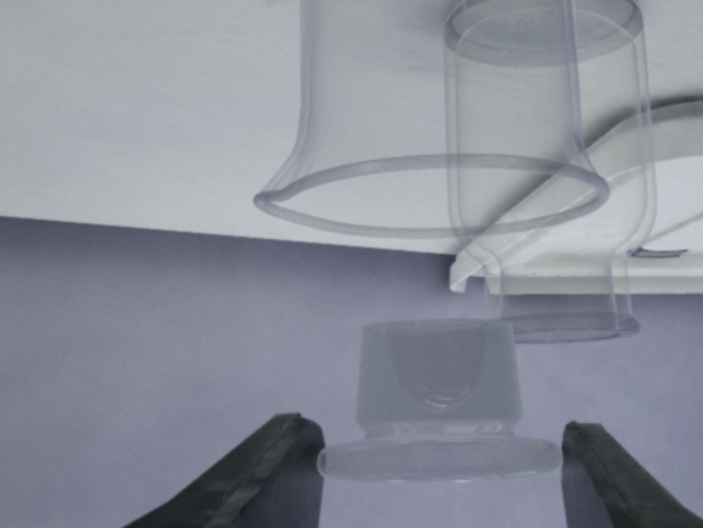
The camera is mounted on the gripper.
Between the clear beaker at 413,105 and the small translucent stopper at 467,382, the distance is 3.9 centimeters.
Going straight from the surface at 322,516 to the surface at 598,372 covers 20.3 centimeters.
The camera's distance to the clear beaker at 413,105 comes out to 13.0 centimeters.
The Euclidean distance from the surface at 306,277 to the surface at 44,334 measures 13.0 centimeters.
